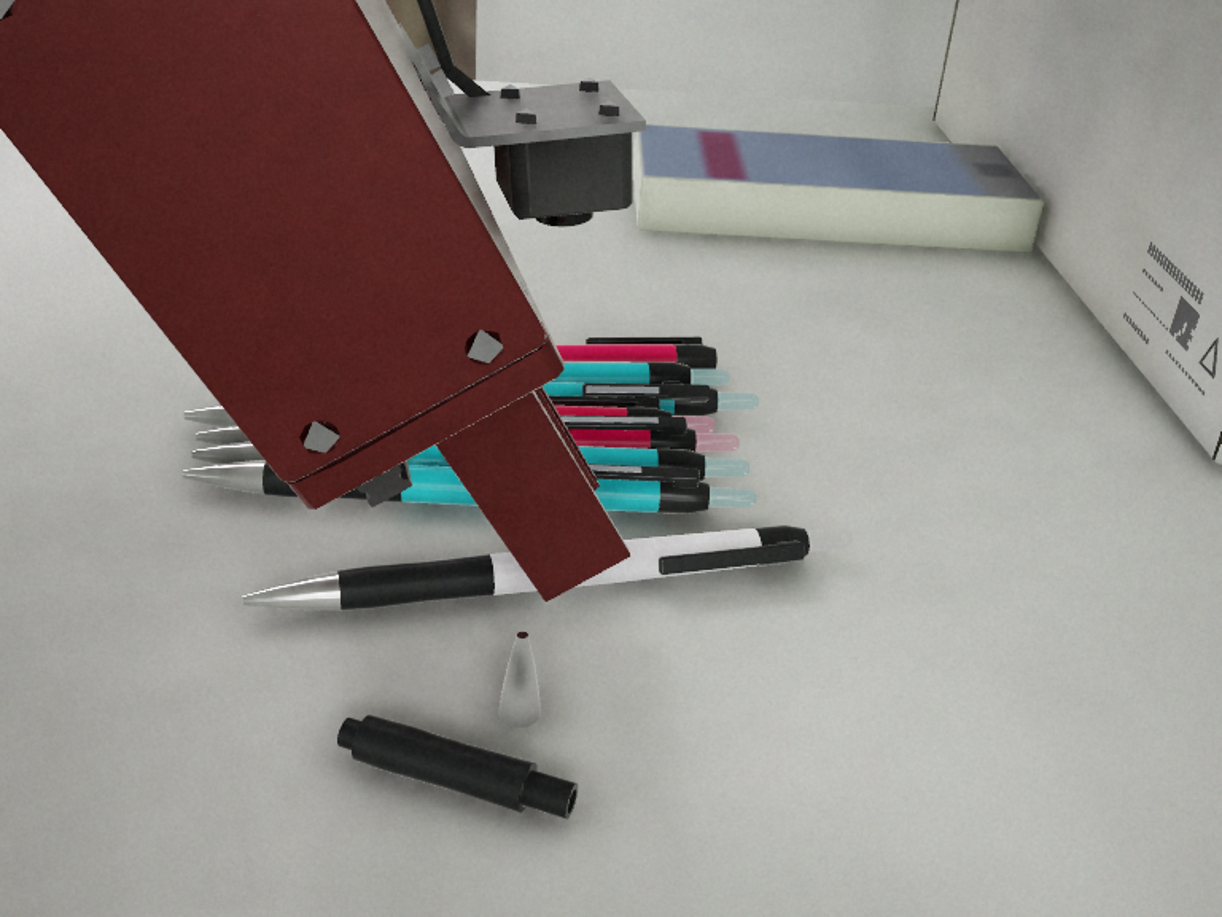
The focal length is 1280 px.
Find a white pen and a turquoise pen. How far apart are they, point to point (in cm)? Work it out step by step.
White pen: at (718, 546), depth ≈ 31.0 cm
Turquoise pen: at (632, 486), depth ≈ 32.9 cm
Difference in the image plane ≈ 2.5 cm
Depth difference = 32.9 - 31.0 = 1.9 cm
Total distance = √(difference in the image plane² + depth difference²) = √(2.5² + 1.9²) = 3.1 cm
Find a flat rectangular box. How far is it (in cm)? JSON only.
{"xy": [729, 190], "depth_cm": 49.3}
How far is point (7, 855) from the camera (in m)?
0.230
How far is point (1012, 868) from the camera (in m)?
0.242
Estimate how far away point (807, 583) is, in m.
0.315
